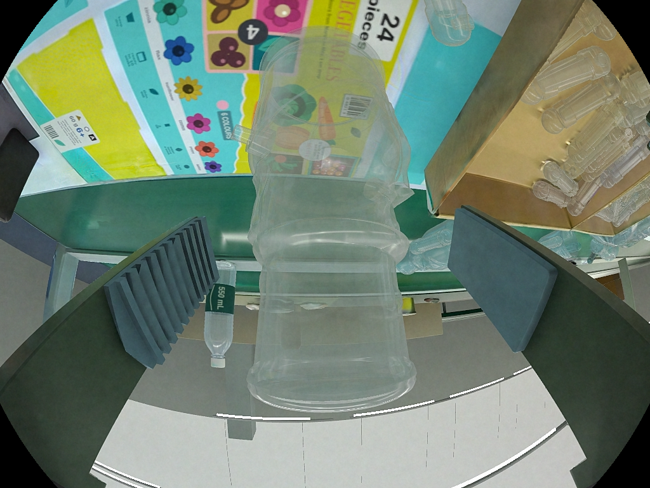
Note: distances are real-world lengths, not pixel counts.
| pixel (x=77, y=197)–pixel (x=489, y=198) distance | 58.4 cm |
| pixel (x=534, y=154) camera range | 18.9 cm |
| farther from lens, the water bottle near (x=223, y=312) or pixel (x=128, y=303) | the water bottle near (x=223, y=312) |
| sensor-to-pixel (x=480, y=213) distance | 6.7 cm |
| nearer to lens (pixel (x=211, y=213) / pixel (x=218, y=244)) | pixel (x=211, y=213) |
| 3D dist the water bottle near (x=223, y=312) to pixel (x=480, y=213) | 50.5 cm |
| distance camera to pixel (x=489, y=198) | 22.8 cm |
